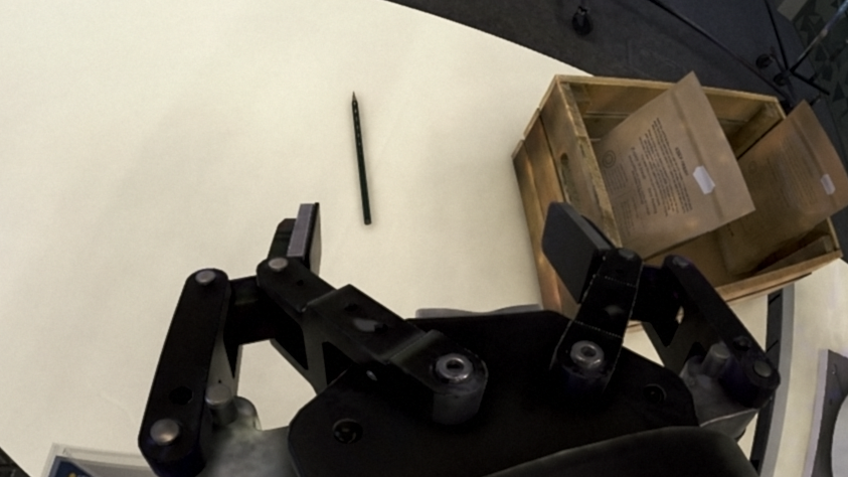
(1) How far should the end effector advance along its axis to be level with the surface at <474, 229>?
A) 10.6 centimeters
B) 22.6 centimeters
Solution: B)
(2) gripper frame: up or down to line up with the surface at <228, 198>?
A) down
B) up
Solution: A)
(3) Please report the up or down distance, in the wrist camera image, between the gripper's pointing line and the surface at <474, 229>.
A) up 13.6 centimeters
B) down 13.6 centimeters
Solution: B)
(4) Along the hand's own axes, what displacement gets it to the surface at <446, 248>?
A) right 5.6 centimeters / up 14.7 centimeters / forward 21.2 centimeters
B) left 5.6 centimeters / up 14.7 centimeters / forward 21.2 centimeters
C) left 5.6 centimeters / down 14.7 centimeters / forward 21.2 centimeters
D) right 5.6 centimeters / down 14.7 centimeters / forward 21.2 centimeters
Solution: D)
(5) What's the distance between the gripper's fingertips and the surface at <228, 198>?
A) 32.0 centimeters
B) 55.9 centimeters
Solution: A)
